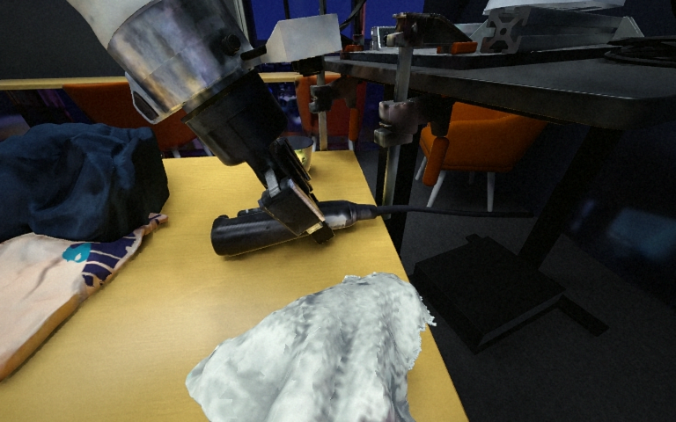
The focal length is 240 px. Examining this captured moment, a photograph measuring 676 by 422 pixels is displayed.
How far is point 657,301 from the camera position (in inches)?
41.02

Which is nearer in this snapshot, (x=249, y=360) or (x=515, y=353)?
(x=249, y=360)

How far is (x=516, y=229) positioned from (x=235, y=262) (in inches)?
66.53

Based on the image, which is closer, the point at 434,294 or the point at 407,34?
the point at 407,34

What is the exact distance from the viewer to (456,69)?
0.849 ft

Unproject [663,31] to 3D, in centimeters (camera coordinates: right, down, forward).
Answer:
(127.6, -70.6, 95.4)

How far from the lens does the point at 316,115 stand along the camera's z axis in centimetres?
184.4

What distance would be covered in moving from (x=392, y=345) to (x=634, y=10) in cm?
178.4

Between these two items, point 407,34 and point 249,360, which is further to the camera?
point 407,34

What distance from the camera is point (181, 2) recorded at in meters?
0.145

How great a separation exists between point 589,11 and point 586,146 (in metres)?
0.934

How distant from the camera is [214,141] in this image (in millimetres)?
194

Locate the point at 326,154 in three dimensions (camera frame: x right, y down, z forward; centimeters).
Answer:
(-2.4, -12.3, 52.9)

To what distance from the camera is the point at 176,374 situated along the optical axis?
0.580 ft

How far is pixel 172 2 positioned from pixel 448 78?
0.213 metres

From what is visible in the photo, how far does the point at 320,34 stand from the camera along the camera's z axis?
152 mm

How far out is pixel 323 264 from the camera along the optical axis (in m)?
0.264
